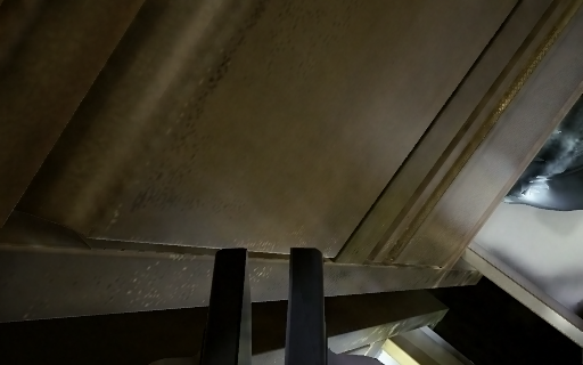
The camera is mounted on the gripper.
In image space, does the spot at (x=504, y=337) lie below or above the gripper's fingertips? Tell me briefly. In the frame, the spot at (x=504, y=337) is below the gripper's fingertips.
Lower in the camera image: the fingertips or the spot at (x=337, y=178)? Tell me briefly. In the camera image, the fingertips appear lower than the spot at (x=337, y=178).
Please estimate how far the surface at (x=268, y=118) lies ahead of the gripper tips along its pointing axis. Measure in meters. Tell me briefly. About 0.041 m, forward only.
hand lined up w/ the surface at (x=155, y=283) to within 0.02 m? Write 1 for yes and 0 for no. 0
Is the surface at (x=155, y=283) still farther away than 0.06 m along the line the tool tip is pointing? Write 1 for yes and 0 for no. 0
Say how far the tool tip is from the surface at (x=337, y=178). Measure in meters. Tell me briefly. Looks like 0.090 m.
